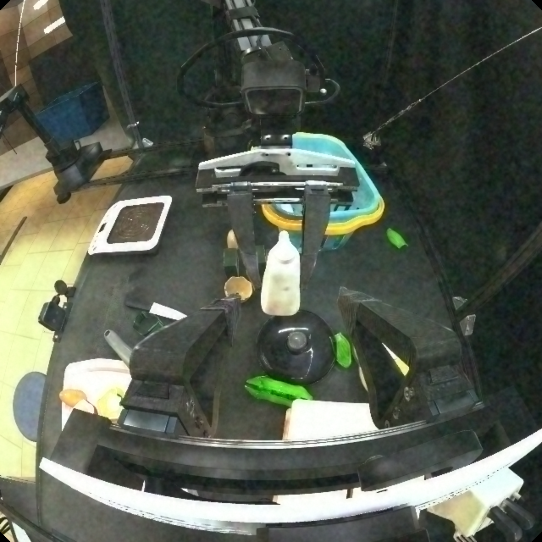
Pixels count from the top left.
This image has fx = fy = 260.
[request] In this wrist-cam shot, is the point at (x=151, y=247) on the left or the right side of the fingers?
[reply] left
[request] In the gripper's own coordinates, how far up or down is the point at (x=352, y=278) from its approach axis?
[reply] down by 14.9 cm
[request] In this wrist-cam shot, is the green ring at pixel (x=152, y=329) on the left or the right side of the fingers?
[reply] left
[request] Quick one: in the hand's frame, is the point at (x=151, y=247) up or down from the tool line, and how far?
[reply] down by 10.1 cm
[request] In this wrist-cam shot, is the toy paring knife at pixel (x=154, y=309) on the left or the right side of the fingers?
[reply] left
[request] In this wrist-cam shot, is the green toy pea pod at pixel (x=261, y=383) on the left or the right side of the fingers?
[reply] left
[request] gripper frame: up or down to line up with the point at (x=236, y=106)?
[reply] up
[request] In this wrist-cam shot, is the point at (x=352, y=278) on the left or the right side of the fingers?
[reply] right
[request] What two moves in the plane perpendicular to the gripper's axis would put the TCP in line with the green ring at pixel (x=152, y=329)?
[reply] left by 19.2 cm, then down by 17.8 cm
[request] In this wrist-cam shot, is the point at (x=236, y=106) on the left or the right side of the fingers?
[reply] left
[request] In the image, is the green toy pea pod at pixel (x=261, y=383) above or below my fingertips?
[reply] below
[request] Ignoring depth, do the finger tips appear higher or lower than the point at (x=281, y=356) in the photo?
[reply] higher
